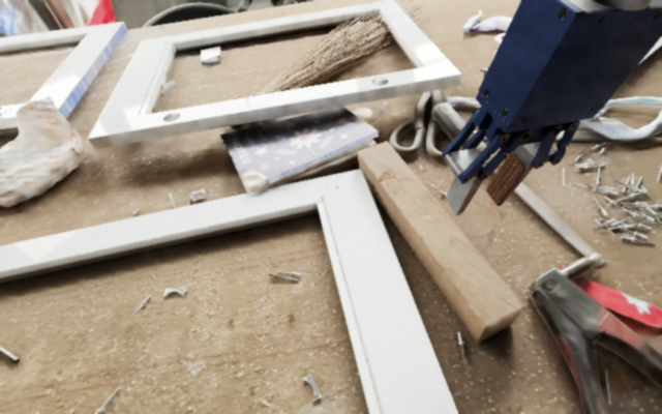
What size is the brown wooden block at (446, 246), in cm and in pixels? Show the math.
Actual size ≈ 27.9 cm
Endpoints: (375, 144), (504, 328)
Size in pixels = √((504 − 375)² + (328 − 144)²) = 225 px
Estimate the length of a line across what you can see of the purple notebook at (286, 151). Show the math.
Actual size ≈ 21.8 cm
Endpoints: (233, 164), (376, 130)
Size in pixels = √((376 − 233)² + (164 − 130)²) = 147 px
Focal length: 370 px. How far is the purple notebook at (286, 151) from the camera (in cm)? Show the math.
Depth = focal length × actual size / size in pixels = 370 × 21.8 / 147 = 54.9 cm
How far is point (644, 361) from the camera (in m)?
0.34
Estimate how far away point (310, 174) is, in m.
0.54
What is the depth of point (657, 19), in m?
0.21
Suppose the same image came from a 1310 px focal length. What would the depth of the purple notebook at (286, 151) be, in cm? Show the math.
Depth = focal length × actual size / size in pixels = 1310 × 21.8 / 147 = 194.3 cm
